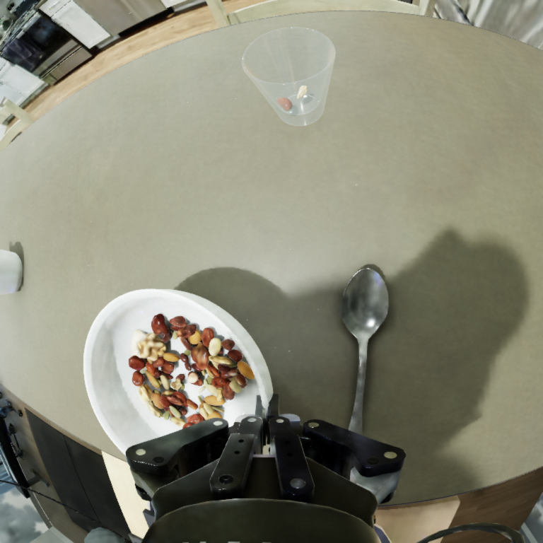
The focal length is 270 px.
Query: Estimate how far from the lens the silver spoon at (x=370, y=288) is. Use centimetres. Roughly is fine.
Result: roughly 21 cm
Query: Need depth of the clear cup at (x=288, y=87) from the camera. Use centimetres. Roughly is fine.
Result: roughly 16 cm
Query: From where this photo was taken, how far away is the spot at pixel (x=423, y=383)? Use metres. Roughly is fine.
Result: roughly 0.21 m
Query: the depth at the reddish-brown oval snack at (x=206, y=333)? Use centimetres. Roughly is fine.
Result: roughly 21 cm
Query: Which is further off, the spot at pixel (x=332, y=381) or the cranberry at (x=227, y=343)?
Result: the spot at pixel (x=332, y=381)
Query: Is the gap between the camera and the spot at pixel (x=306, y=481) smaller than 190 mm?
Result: yes
